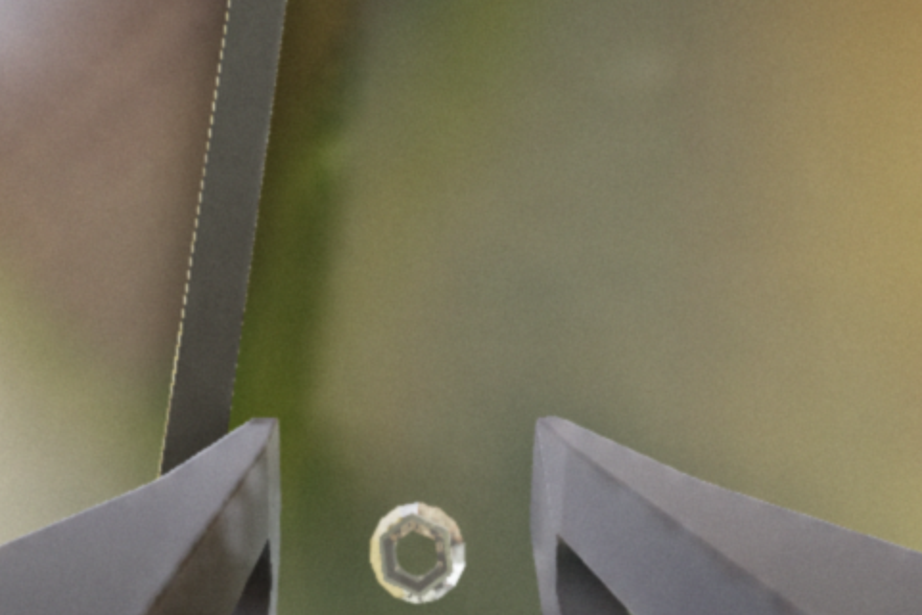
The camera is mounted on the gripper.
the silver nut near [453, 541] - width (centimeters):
1.1
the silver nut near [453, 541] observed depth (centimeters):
13.0
